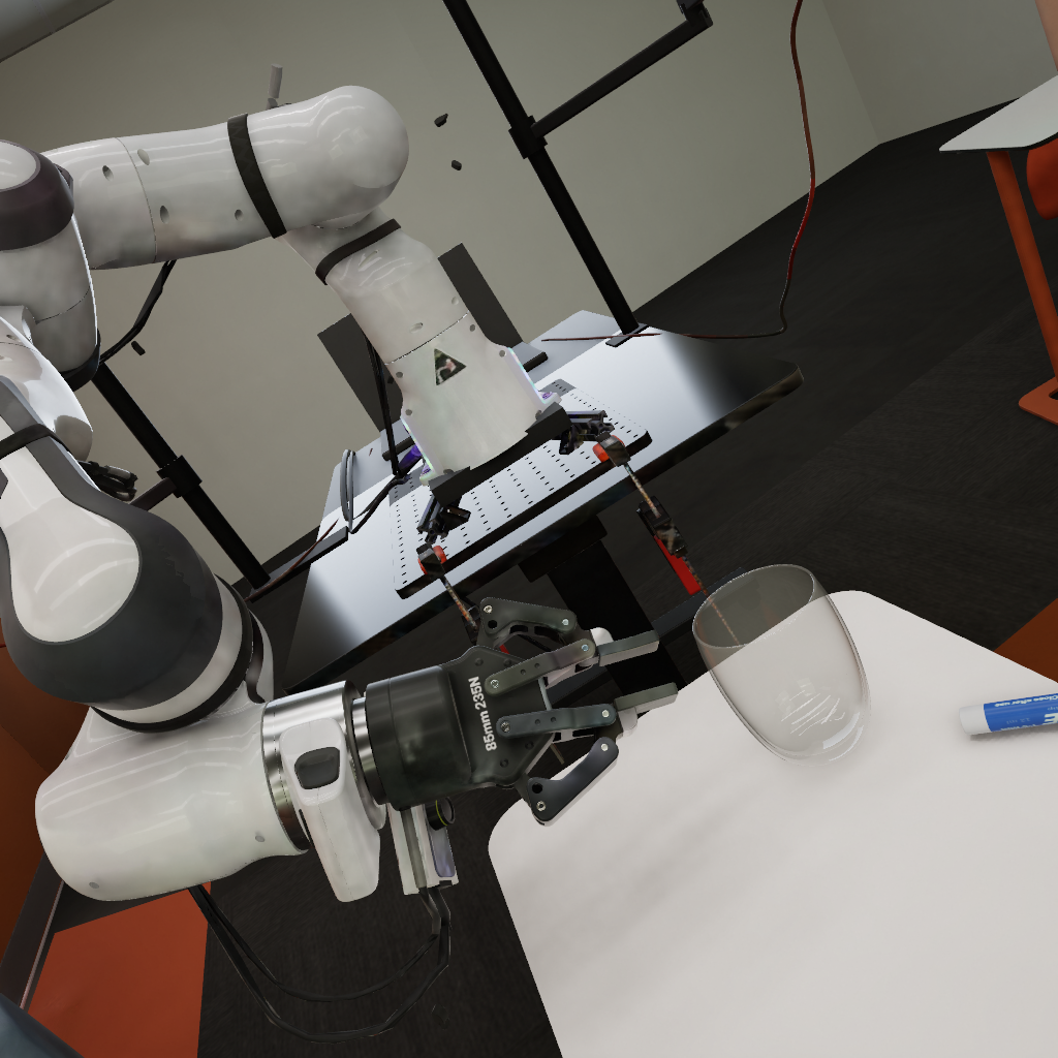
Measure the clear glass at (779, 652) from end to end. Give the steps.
Physical size ≈ 12.8 cm
Edges: (738, 576), (838, 760)
Apparent size = √((838 − 738)² + (760 − 576)²) = 209 px
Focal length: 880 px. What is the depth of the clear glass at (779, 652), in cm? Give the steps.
Distance from the camera = focal length × physical size ÷ apparent size = 880 × 12.8 ÷ 209 = 53.9 cm
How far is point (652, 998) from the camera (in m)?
0.485
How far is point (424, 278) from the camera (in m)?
0.911
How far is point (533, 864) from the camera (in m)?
0.631
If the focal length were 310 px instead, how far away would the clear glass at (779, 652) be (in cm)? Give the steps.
Distance from the camera = focal length × physical size ÷ apparent size = 310 × 12.8 ÷ 209 = 19.0 cm
